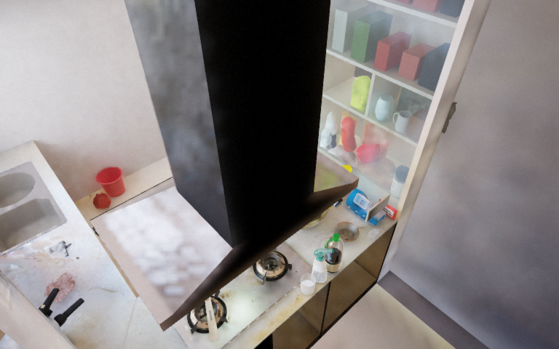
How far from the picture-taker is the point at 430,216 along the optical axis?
2237 millimetres

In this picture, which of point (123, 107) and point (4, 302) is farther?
point (123, 107)

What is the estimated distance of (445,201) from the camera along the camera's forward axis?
6.891 feet

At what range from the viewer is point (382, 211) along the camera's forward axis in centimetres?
220.2

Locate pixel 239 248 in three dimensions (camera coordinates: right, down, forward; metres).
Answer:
(-0.125, 0.228, 1.131)

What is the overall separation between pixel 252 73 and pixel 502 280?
6.540 feet

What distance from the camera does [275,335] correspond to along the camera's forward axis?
2.380m

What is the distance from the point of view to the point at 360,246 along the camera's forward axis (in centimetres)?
208.3

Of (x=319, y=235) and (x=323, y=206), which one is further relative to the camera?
(x=319, y=235)

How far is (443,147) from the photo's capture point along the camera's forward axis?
193.8 cm

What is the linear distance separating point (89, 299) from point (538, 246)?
2.254 meters

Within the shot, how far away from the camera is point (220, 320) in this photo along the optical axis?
176.3cm

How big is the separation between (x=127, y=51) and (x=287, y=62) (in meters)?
2.557

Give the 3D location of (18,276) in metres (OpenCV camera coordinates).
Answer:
(-1.390, 0.545, 1.950)

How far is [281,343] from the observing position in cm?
234.3

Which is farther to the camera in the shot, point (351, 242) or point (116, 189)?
point (116, 189)

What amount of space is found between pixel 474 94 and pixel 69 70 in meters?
2.714
